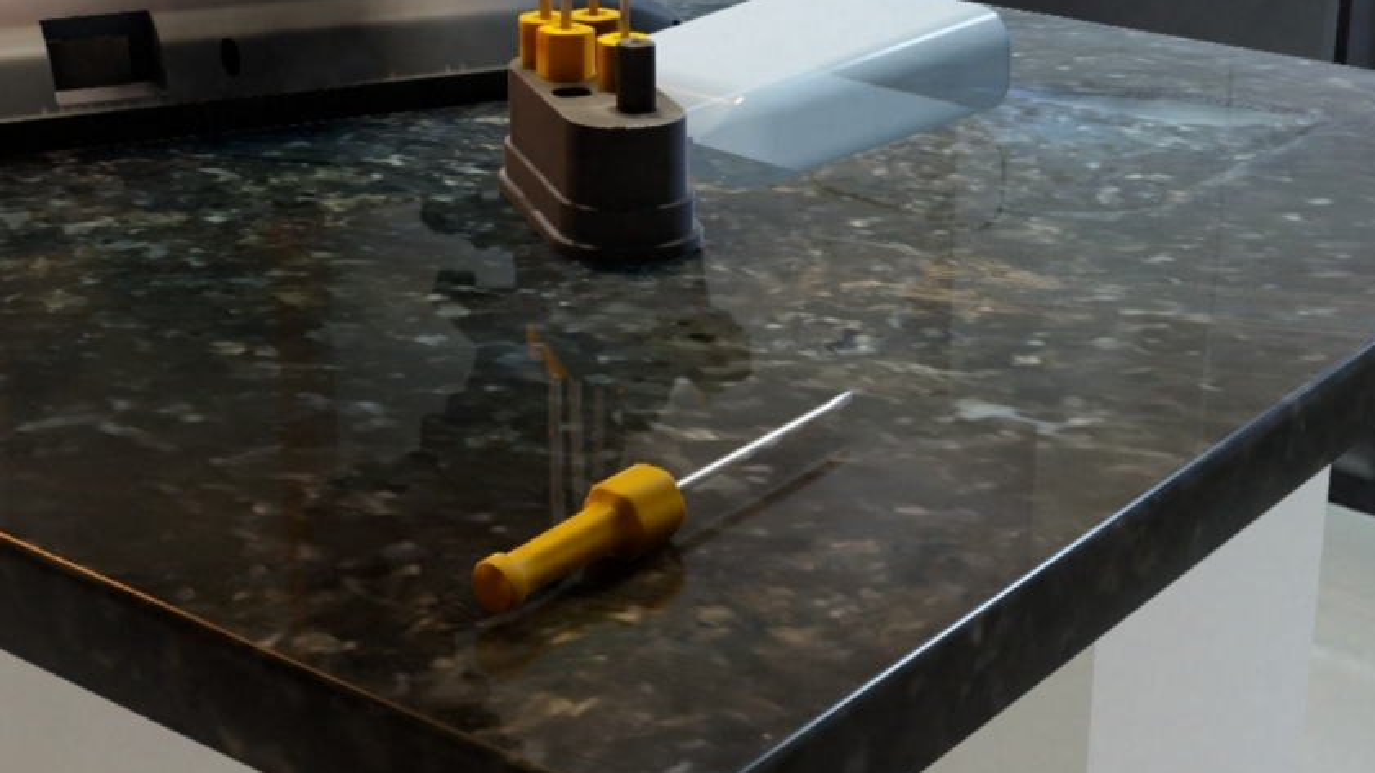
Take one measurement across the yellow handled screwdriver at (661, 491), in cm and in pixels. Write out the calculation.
Actual span ≈ 1.5 cm
Edge pixels: (646, 464), (680, 524)
Span in pixels = sqrt((680 - 646)^2 + (524 - 464)^2) = 69 px
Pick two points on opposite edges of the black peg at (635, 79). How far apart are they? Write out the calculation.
Actual span ≈ 2.3 cm
Edge pixels: (635, 37), (635, 113)
Span in pixels = 113 - 37 = 76 px
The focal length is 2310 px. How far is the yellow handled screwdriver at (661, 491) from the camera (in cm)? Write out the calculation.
Depth = focal length * actual span / span in pixels = 2310 * 1.5 / 69 = 50.2 cm
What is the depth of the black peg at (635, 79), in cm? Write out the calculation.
Depth = focal length * actual span / span in pixels = 2310 * 2.3 / 76 = 69.9 cm
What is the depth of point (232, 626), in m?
0.474
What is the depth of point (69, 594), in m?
0.498
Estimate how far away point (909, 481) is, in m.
0.549
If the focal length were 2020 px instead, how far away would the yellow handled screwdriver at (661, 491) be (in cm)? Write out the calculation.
Depth = focal length * actual span / span in pixels = 2020 * 1.5 / 69 = 43.9 cm
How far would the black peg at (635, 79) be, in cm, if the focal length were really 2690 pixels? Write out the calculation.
Depth = focal length * actual span / span in pixels = 2690 * 2.3 / 76 = 81.4 cm
